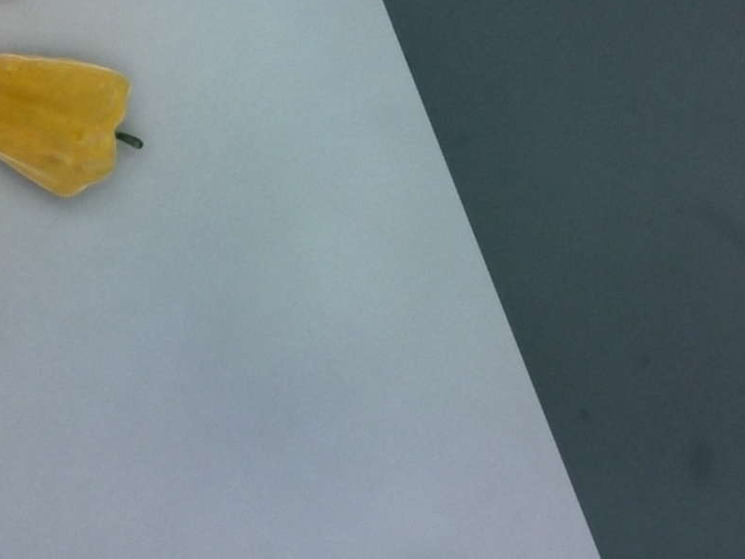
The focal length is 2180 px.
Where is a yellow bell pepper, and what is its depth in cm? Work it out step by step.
Position in the image: (71, 105)
Opposite edges: (41, 185), (70, 59)
Size in pixels = √((70 - 41)² + (185 - 59)²) = 129 px
Actual size ≈ 7.5 cm
Distance = focal length · actual size / size in pixels = 2180 · 7.5 / 129 = 126.7 cm
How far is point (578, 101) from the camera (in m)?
2.236
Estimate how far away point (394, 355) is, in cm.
133.3
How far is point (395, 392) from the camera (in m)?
1.329
